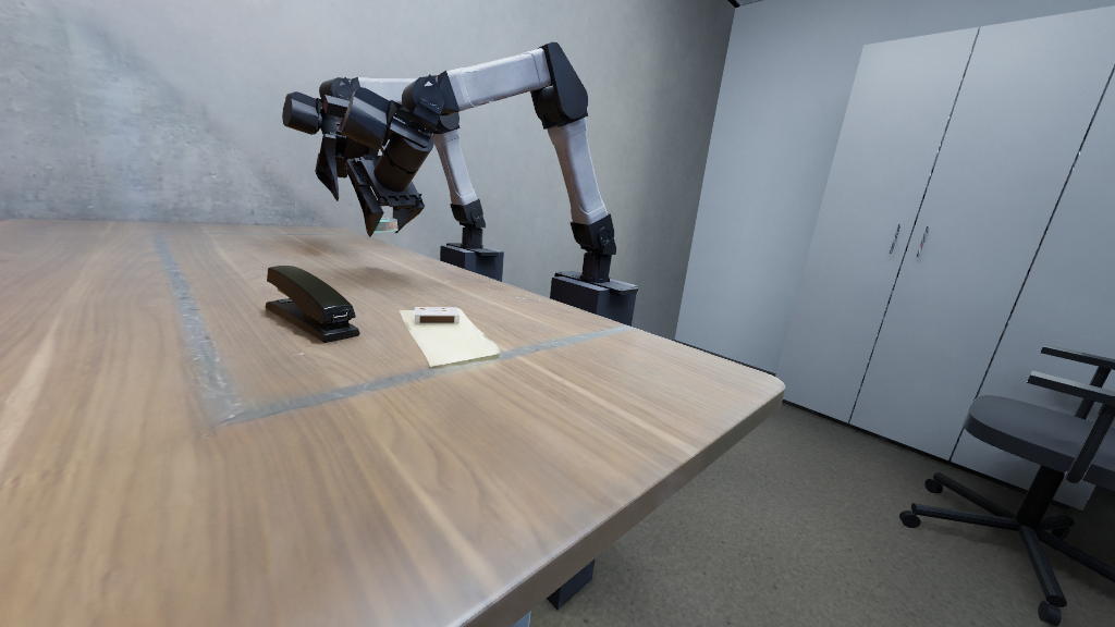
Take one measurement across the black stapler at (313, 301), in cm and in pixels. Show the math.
Actual span ≈ 5.7 cm
Edges: (298, 327), (325, 282)
Span in pixels = √((325 - 298)² + (327 - 282)²) = 52 px
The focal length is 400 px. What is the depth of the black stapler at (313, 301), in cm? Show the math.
Distance = focal length · actual span / span in pixels = 400 · 5.7 / 52 = 43.8 cm
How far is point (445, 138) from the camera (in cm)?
105.8
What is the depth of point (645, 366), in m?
0.443
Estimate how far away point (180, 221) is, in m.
1.142
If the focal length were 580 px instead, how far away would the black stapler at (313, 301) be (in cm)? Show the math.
Distance = focal length · actual span / span in pixels = 580 · 5.7 / 52 = 63.6 cm
